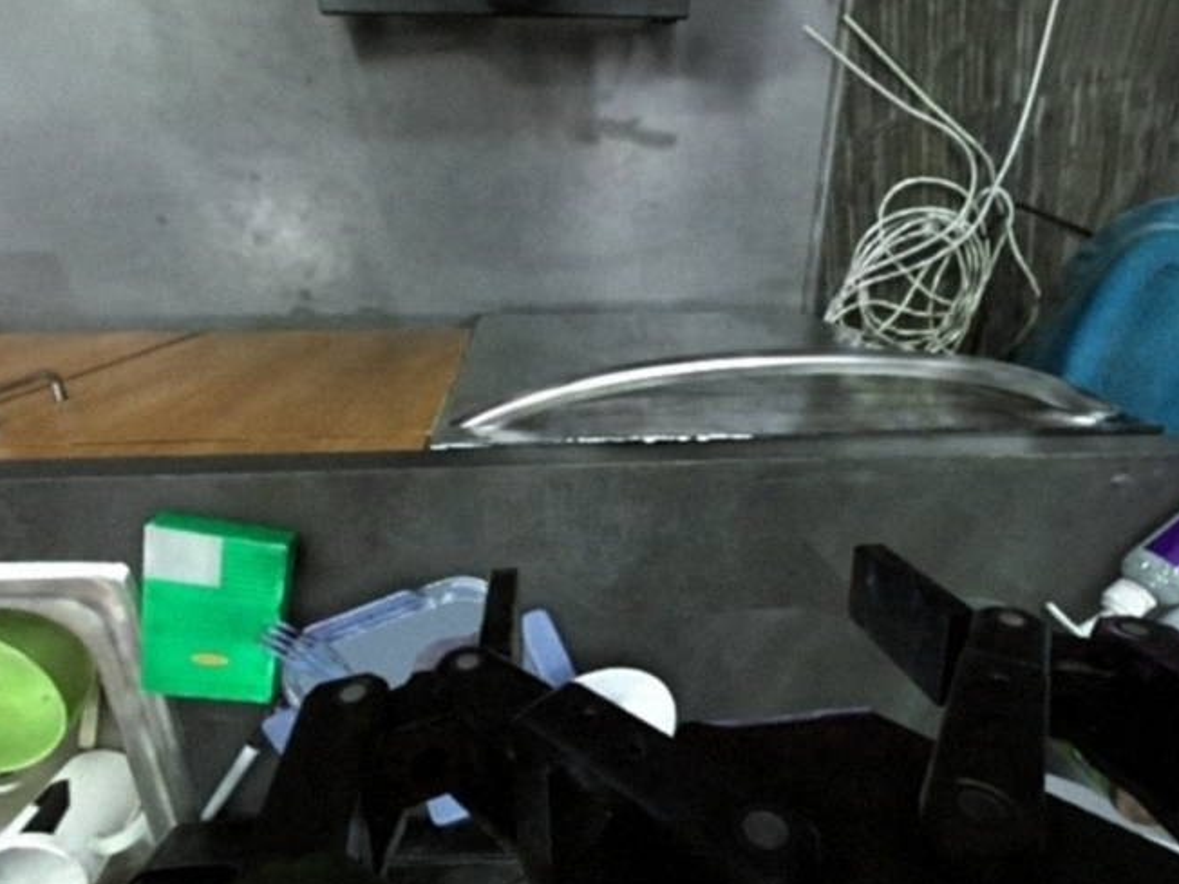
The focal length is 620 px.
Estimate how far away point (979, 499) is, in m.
0.466
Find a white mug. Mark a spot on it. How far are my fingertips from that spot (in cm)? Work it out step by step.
Where the fingertips would meet: pixel (678, 568), depth ≈ 17.1 cm
White mug: pixel (73, 855), depth ≈ 52.2 cm
Forward = object depth - fingertip depth = 52.2 - 17.1 = 35.1 cm
Right of the fingertips ≈ -45.9 cm
Down from the fingertips ≈ 30.5 cm
Straight-line distance = √(forward² + right² + down²) = √(35.1² + (-45.9)² + 30.5²) = 65.3 cm
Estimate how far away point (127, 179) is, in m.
1.073
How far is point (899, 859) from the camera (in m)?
0.071
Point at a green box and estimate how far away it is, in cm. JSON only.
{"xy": [205, 651], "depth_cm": 41.4}
